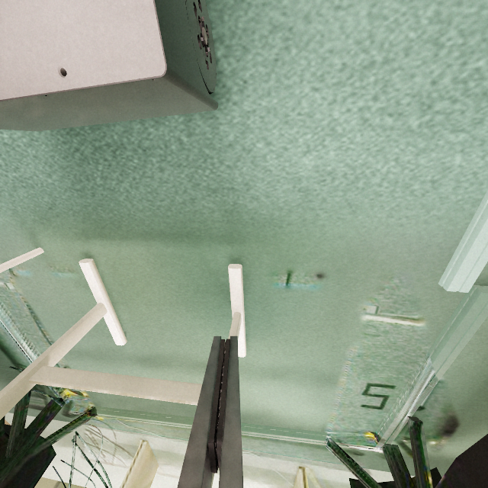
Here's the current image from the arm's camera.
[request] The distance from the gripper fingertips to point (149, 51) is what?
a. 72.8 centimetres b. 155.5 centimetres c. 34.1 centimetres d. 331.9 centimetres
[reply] c
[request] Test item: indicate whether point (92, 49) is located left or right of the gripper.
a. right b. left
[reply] b
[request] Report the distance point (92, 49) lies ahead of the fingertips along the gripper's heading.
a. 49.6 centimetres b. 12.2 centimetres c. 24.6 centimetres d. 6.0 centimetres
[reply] c
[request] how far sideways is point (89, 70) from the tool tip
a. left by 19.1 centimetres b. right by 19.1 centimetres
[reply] a
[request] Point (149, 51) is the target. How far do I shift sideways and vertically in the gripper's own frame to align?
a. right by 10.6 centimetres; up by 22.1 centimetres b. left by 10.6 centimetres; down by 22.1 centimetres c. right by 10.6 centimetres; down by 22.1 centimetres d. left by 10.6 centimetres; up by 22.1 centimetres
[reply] d
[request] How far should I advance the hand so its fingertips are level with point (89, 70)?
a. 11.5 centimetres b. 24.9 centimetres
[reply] b
